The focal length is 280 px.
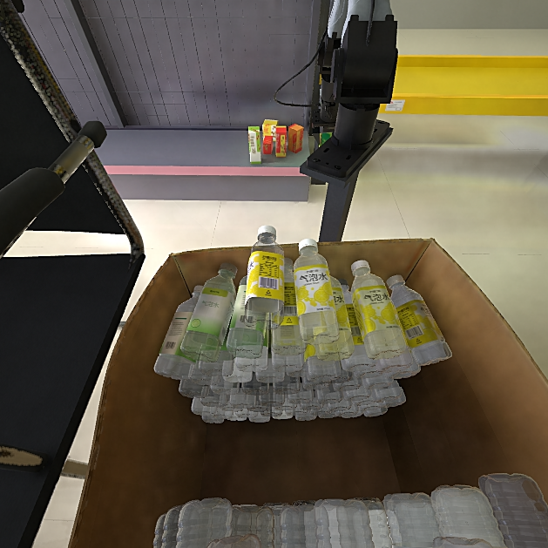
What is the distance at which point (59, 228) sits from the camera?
0.474 m

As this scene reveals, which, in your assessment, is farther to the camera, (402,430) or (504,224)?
(504,224)

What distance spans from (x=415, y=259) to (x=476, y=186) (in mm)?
1151

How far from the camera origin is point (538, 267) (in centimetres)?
102.4

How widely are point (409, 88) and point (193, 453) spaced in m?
1.530

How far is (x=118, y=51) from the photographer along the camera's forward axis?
115.9 cm

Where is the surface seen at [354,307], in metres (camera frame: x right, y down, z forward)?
(0.138, 0.057, 0.476)

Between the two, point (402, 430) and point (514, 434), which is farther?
point (402, 430)

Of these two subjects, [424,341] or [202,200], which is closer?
[424,341]

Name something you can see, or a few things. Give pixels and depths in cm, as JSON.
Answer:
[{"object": "clear bottle", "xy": [257, 309], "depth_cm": 37.2}, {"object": "lime soda bottle", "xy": [213, 315], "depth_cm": 42.4}, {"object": "lemon soda bottle", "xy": [321, 326], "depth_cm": 36.1}]

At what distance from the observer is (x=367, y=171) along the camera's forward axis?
1422 mm

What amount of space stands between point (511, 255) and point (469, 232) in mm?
168

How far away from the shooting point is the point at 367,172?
1.417m

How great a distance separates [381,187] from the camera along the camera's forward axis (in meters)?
1.333

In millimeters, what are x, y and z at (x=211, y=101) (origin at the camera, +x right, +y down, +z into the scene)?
(-296, -814, 1299)

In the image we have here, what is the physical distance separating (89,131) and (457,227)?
4.239 ft

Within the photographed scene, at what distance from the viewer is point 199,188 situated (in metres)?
1.228

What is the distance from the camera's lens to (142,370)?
1.368ft
